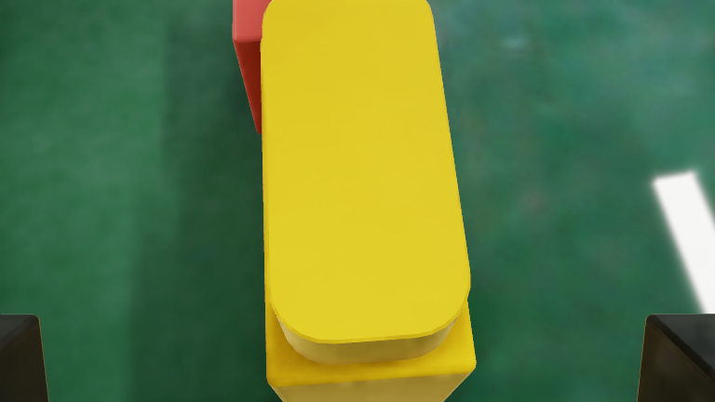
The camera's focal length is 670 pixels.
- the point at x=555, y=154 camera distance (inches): 6.2
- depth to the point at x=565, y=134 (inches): 6.3
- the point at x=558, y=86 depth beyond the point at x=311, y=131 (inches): 2.7
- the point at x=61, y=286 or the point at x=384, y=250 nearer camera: point at x=384, y=250
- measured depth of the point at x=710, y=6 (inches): 6.9
